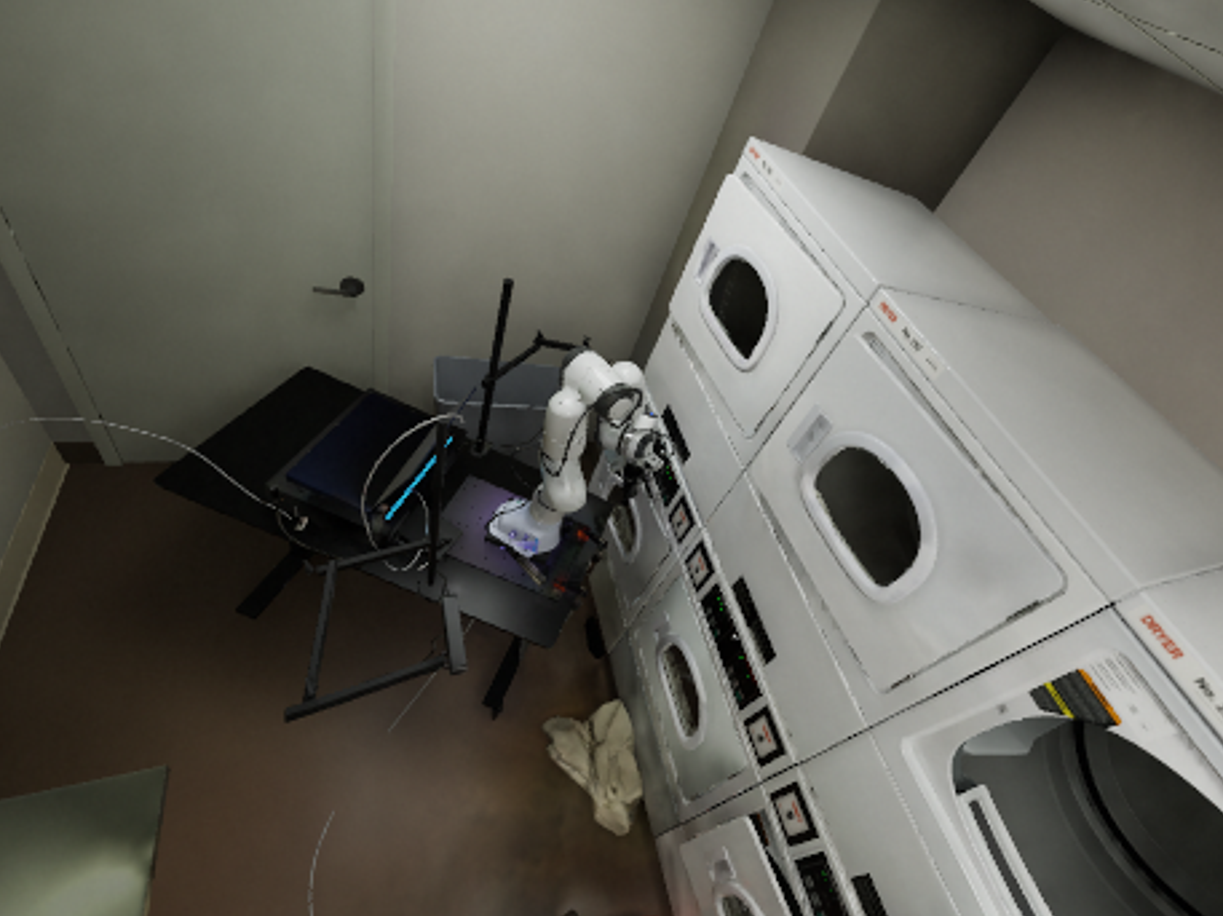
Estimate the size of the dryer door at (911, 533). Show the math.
True size ~ 58.2 cm
Opposite edges: (818, 375), (973, 638)
Size in pixels = sqrt((973 - 818)**2 + (638 - 375)**2) = 305 px
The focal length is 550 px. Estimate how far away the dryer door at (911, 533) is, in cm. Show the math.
Depth = focal length * true size / size in pixels = 550 * 58.2 / 305 = 105.0 cm
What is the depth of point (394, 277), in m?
2.051
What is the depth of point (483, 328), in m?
2.344
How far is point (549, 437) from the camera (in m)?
1.403
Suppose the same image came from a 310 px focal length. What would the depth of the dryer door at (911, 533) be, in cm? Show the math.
Depth = focal length * true size / size in pixels = 310 * 58.2 / 305 = 59.2 cm
